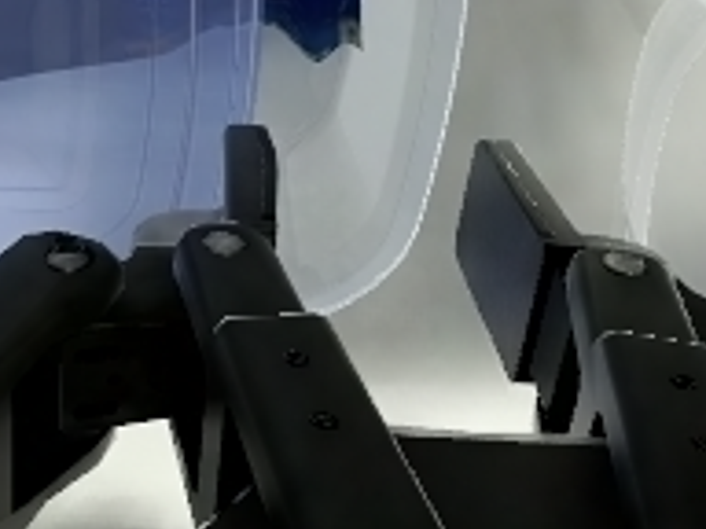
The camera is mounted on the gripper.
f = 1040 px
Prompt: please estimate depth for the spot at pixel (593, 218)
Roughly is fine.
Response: ~31 cm

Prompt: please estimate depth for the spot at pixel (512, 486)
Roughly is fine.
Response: ~10 cm

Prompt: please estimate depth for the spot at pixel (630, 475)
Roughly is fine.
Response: ~10 cm

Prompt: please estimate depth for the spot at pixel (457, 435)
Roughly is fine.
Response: ~10 cm

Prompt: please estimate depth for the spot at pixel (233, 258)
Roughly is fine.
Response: ~12 cm

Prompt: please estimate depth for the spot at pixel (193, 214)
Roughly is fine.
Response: ~14 cm

